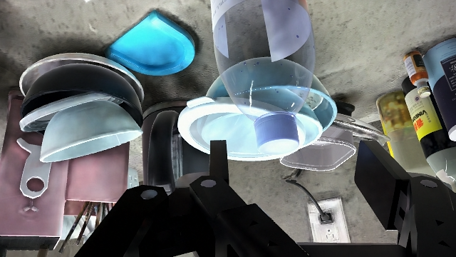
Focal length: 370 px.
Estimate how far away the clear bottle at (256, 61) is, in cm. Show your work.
Actual size ≈ 7.3 cm
Edge pixels: (216, 64), (315, 57)
Apparent size = √((315 - 216)² + (64 - 57)²) = 99 px
Depth = focal length · actual size / apparent size = 370 · 7.3 / 99 = 27.3 cm
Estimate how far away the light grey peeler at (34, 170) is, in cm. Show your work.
Actual size ≈ 8.6 cm
Edge pixels: (33, 144), (36, 197)
Apparent size = √((36 - 33)² + (197 - 144)²) = 53 px
Depth = focal length · actual size / apparent size = 370 · 8.6 / 53 = 60.0 cm
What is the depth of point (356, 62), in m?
0.614
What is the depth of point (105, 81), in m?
0.513
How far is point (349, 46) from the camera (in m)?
0.575
